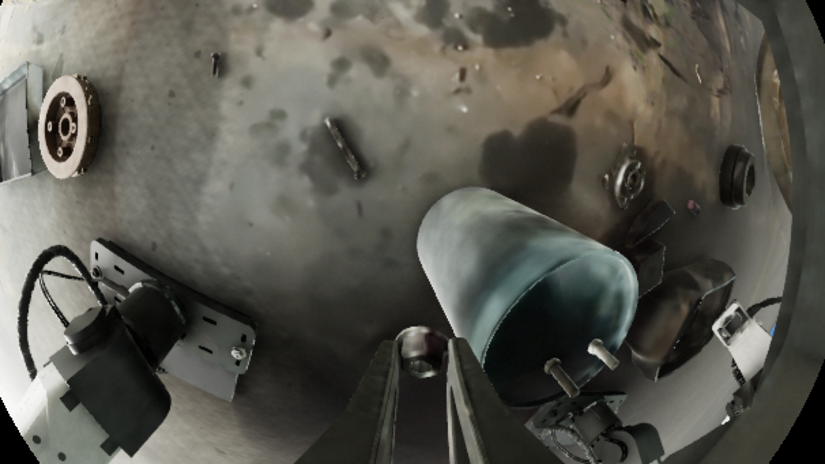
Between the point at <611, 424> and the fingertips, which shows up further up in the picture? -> The fingertips
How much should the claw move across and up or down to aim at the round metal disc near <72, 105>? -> 346 millimeters left, 97 millimeters up
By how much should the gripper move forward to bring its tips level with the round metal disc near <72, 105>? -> Around 124 millimeters
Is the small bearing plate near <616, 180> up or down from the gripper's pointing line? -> Down
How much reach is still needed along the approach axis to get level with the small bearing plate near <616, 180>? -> Around 198 millimeters
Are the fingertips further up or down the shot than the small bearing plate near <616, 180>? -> Down
